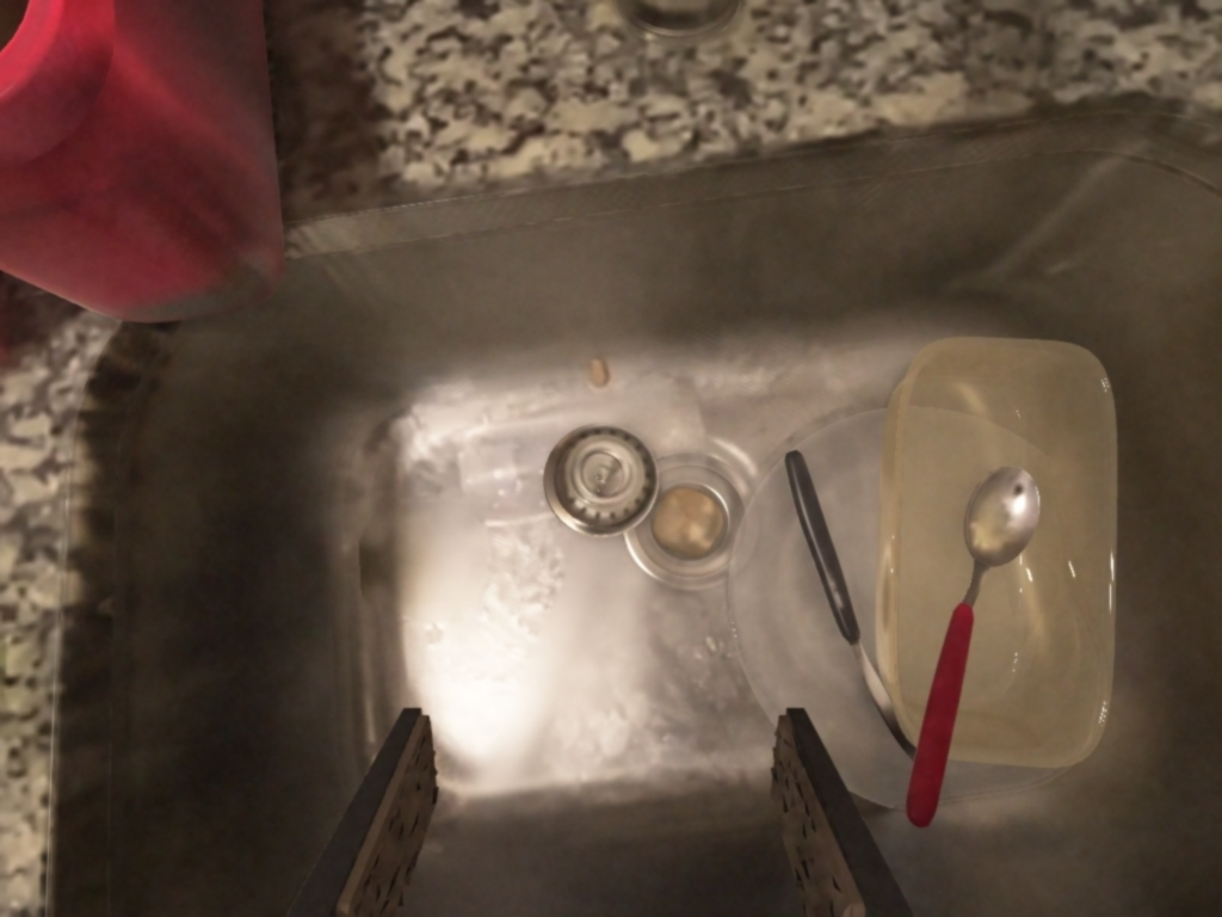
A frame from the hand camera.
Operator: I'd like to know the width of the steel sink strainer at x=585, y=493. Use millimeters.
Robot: 72 mm
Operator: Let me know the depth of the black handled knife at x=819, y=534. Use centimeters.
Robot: 34.2 cm
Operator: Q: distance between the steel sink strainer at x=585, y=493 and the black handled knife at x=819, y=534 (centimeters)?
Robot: 13.7 cm
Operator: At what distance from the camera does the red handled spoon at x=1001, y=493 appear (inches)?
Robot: 13.7 in
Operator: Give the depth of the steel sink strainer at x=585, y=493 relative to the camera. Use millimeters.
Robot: 367 mm
